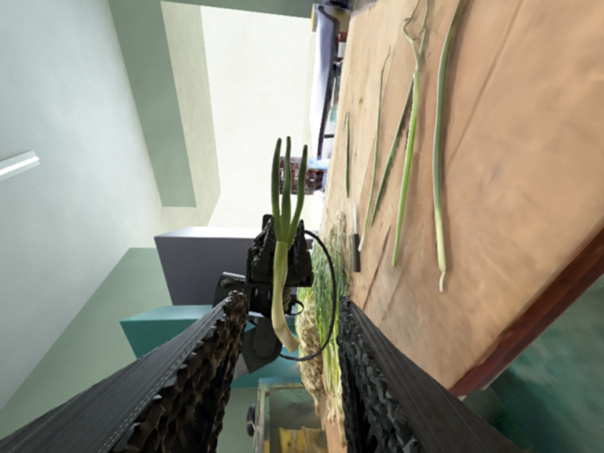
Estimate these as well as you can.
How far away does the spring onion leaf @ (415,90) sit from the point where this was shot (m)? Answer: 0.334
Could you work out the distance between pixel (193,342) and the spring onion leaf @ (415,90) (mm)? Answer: 393
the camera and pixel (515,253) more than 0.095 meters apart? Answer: yes
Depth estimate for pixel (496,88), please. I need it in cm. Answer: 23.2
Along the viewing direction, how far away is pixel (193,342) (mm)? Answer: 59
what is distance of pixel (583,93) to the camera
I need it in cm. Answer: 16.4
